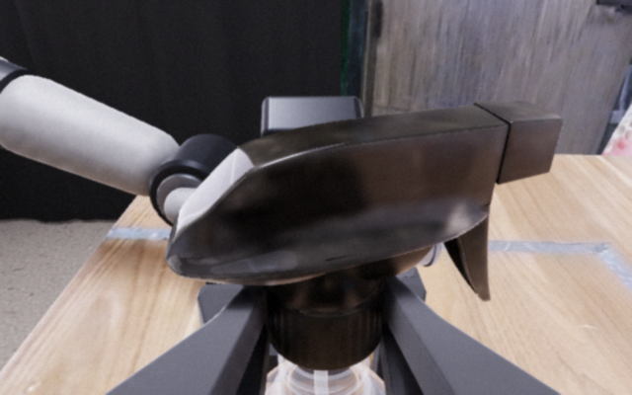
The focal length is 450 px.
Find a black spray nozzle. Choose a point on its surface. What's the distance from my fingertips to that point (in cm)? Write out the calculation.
Where the fingertips would meet: at (324, 287), depth ≈ 12.9 cm
Black spray nozzle: at (267, 220), depth ≈ 9.4 cm
Ahead = object depth − fingertip depth = 9.4 − 12.9 = -3.5 cm
Right of the fingertips ≈ -1.3 cm
Down from the fingertips ≈ -2.1 cm
Total distance = √(ahead² + right² + down²) = √((-3.5)² + (-1.3)² + (-2.1)²) = 4.3 cm
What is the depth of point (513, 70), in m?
1.728
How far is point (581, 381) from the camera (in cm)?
28.7
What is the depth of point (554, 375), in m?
0.291
